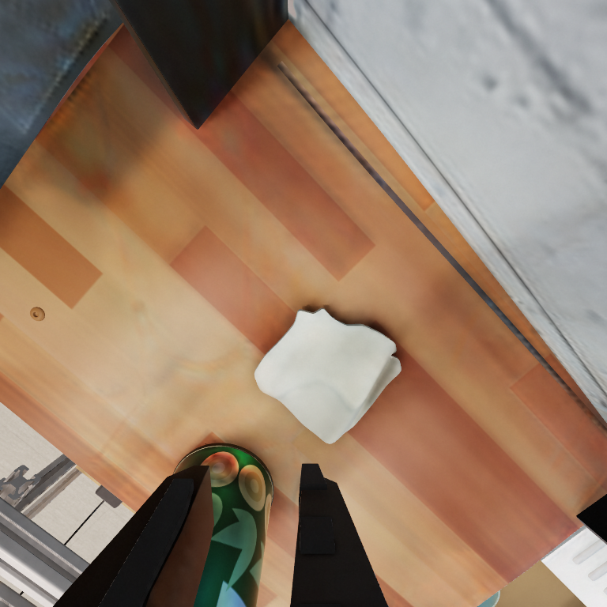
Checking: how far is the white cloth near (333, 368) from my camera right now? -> The distance from the camera to the white cloth near (333, 368) comes out to 14 centimetres.
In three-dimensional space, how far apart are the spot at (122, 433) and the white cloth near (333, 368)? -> The real-world distance between the spot at (122, 433) and the white cloth near (333, 368) is approximately 14 centimetres.
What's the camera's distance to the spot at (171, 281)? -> The spot at (171, 281) appears at a camera distance of 14 centimetres.
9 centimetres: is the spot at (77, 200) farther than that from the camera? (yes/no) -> Yes
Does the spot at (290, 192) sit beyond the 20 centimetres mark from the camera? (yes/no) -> No
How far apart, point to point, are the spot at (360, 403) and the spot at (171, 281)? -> In the real scene, the spot at (360, 403) and the spot at (171, 281) are separated by 13 centimetres, point to point.
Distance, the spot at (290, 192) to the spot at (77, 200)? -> The estimated distance from the spot at (77, 200) to the spot at (290, 192) is 11 centimetres.
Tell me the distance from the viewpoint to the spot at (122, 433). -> The z-distance from the camera to the spot at (122, 433) is 15 centimetres.
